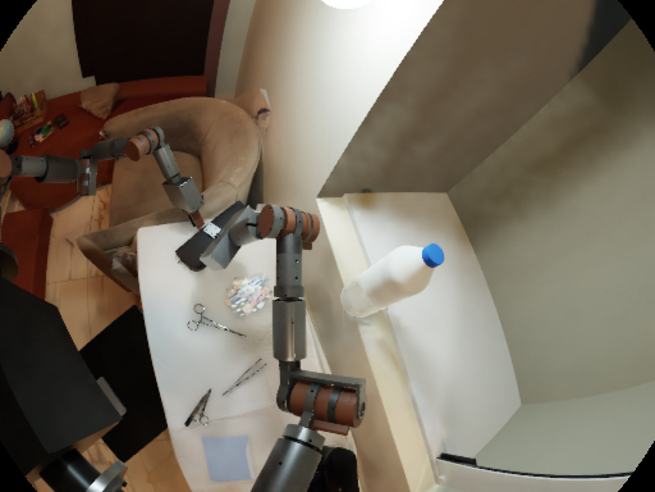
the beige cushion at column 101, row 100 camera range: 95.3 centimeters
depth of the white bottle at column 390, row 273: 36.8 centimeters
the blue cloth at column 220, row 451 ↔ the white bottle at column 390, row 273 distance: 62.9 centimeters
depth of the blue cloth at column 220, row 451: 49.5 centimeters
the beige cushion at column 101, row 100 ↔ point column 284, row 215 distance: 157.0 centimeters
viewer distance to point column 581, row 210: 41.4 centimeters
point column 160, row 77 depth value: 125.6 centimeters
